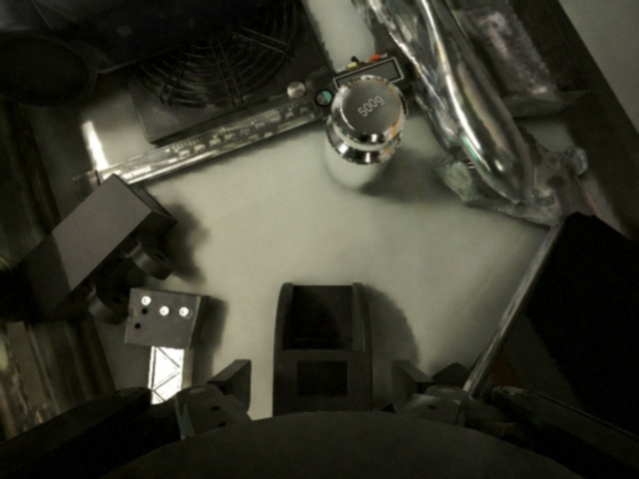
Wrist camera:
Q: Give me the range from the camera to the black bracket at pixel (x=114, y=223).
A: Somewhere near 16.0 cm.
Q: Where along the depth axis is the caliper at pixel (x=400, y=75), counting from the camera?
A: Depth: 18.4 cm.
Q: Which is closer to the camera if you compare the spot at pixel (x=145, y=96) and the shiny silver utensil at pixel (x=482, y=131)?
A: The shiny silver utensil at pixel (x=482, y=131) is nearer the lens.
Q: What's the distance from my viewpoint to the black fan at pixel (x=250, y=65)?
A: The black fan at pixel (x=250, y=65) sits about 20.0 cm away.
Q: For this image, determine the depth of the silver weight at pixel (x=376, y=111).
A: I'd say 13.4 cm.
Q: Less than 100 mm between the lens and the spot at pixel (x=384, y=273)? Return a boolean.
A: False
